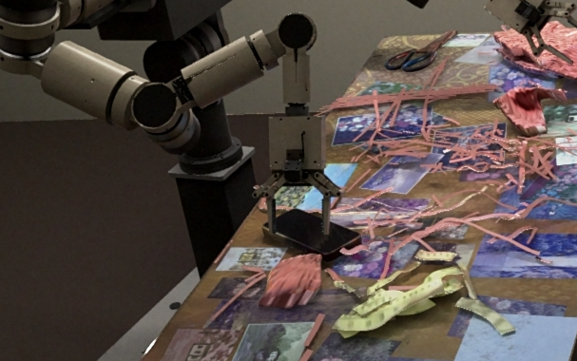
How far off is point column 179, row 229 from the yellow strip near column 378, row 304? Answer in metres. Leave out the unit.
2.15

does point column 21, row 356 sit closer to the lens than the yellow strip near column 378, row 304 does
No.

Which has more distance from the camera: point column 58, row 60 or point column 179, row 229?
point column 179, row 229

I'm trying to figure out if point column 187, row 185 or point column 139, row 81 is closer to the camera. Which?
point column 139, row 81

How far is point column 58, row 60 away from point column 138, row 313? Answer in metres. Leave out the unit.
1.54

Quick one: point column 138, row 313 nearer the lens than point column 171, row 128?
No.

